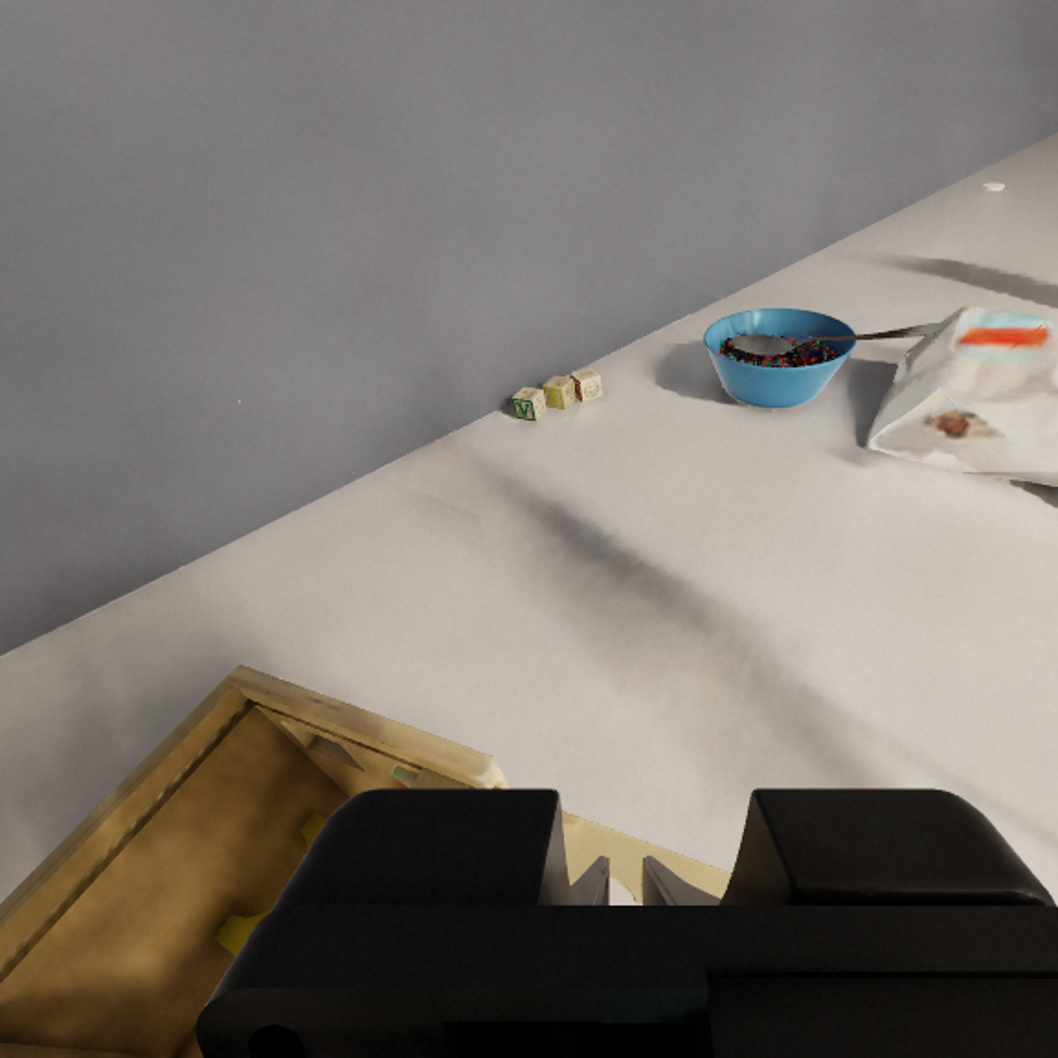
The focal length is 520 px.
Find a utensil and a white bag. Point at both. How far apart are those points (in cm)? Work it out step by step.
Utensil: pixel (752, 348), depth ≈ 66.3 cm
White bag: pixel (954, 412), depth ≈ 51.4 cm
Gap in the image plane ≈ 19.4 cm
Depth gap = 66.3 - 51.4 = 14.9 cm
Straight-line distance = √(gap in the image plane² + depth gap²) = √(19.4² + 14.9²) = 24.5 cm
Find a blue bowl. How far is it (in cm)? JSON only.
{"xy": [735, 375], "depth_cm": 60.6}
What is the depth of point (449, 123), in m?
0.501
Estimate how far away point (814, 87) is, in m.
0.837
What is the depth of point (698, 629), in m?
0.410
